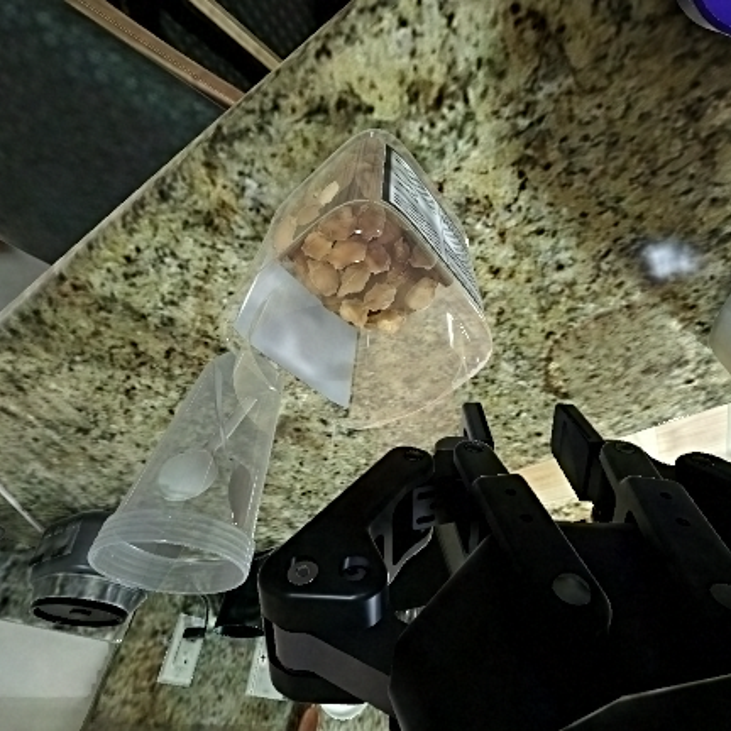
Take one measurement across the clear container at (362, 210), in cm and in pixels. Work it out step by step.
Physical size: about 17.6 cm
Edge pixels: (257, 425), (460, 222)
Apparent size = sqrt((460 - 257)^2 + (425 - 222)^2) = 287 px
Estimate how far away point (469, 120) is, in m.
0.260
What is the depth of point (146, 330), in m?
0.372
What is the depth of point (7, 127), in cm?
53.4
